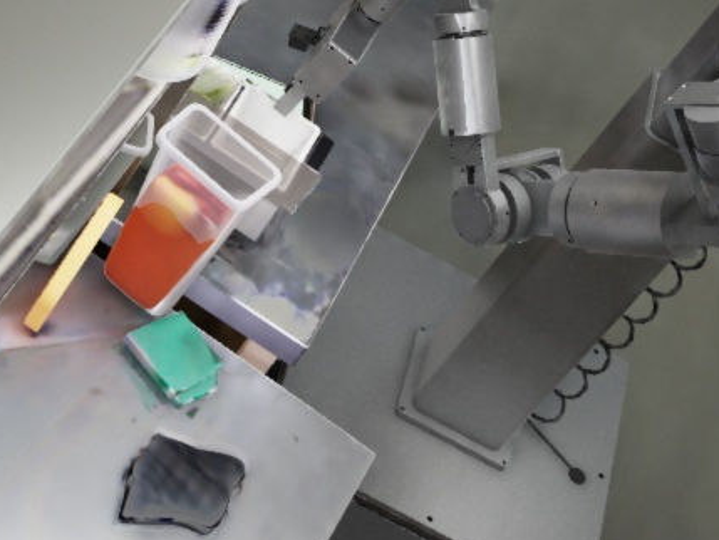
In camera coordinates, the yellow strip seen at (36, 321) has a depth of 293 centimetres.
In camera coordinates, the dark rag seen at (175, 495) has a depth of 289 centimetres.
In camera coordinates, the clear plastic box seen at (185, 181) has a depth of 291 centimetres.
